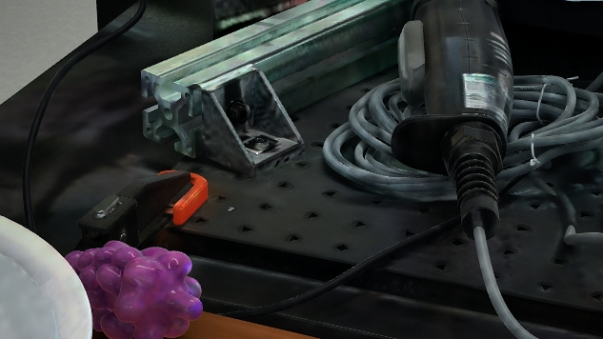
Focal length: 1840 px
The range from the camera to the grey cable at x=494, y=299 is 0.804m.
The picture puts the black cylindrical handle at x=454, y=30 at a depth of 0.994m.
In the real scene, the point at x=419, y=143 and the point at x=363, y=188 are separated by 0.050m, point to point.
